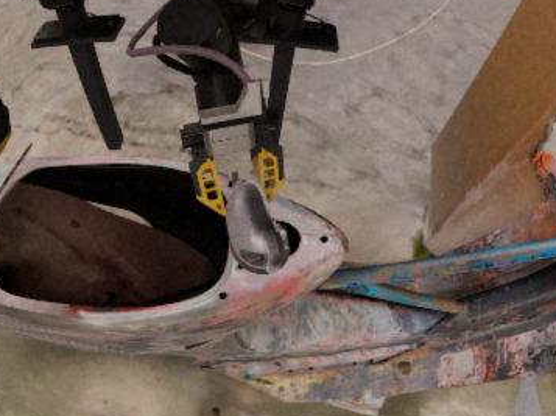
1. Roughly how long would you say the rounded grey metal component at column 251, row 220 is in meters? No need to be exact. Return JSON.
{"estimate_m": 0.11}
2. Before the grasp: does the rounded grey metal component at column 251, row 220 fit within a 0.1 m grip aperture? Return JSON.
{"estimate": true}
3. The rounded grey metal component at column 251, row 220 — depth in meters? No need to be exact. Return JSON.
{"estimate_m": 0.36}
